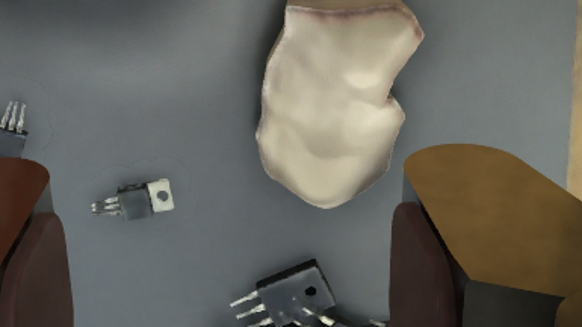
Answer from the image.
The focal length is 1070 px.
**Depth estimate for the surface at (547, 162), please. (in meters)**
It's roughly 0.325 m from the lens.

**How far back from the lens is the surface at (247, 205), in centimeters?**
The camera is 32.6 cm from the surface at (247, 205).

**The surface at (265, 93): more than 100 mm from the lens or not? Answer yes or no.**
Yes

